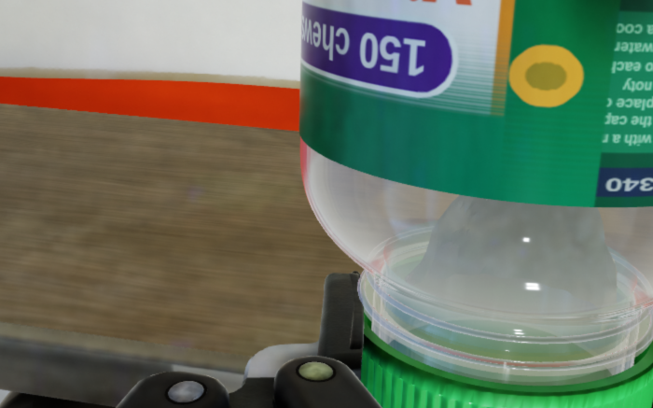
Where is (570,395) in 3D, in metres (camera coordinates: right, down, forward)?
(0.039, 0.030, 0.126)

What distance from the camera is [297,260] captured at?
1.008 feet

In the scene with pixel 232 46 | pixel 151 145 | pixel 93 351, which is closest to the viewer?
pixel 93 351

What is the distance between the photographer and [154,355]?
0.230 m

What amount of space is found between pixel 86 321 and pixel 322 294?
7.6 cm

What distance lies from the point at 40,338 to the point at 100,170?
18.6 cm

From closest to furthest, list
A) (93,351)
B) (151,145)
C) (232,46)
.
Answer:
(93,351), (151,145), (232,46)

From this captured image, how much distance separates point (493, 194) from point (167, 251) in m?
0.221

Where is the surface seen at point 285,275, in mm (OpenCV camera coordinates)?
(-14, 26, 293)

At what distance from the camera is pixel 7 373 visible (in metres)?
0.241

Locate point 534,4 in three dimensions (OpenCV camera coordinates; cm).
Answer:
(2.6, -2.5, 9.8)

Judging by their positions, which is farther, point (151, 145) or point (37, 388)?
point (151, 145)

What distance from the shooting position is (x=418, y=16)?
0.344 feet

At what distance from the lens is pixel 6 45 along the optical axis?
0.985 metres

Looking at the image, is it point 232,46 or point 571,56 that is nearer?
point 571,56

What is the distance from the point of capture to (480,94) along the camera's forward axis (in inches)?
4.07

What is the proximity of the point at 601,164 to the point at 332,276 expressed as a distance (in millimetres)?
69

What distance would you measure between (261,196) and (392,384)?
0.813ft

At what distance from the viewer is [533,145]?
0.103m

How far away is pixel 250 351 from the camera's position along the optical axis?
0.239 m

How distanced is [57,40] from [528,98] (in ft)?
3.124

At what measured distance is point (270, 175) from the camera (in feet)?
1.361

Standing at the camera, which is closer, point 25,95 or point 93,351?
point 93,351
